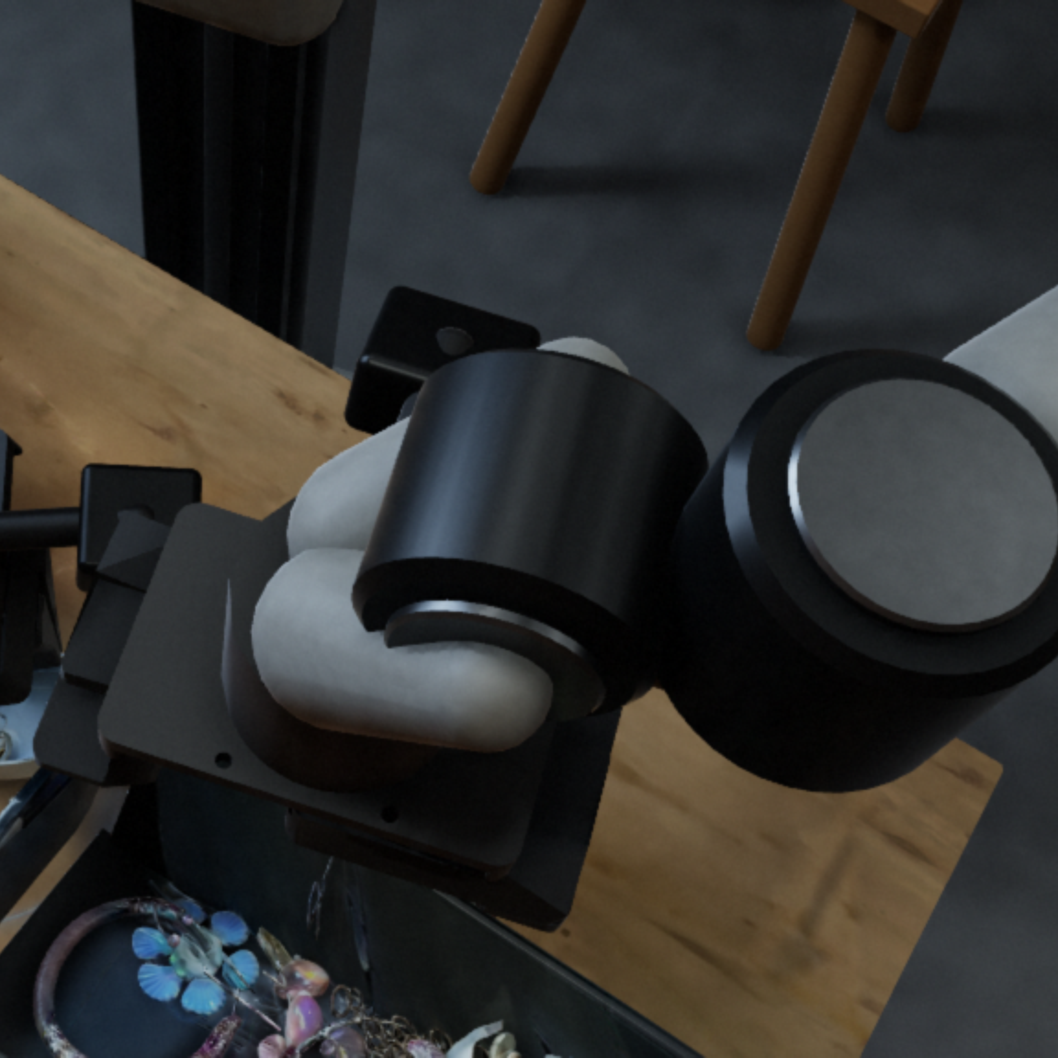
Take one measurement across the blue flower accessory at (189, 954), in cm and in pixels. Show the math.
Actual size ≈ 4.7 cm
Edge pixels: (134, 932), (257, 982)
Apparent size = √((257 − 134)² + (982 − 932)²) = 133 px
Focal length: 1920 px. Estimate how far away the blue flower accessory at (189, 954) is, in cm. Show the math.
Depth = focal length × actual size / apparent size = 1920 × 4.7 / 133 = 67.8 cm
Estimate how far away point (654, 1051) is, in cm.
62.7
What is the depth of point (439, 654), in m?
0.344
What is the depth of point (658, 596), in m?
0.342
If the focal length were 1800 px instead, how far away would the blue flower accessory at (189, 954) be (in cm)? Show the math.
Depth = focal length × actual size / apparent size = 1800 × 4.7 / 133 = 63.6 cm
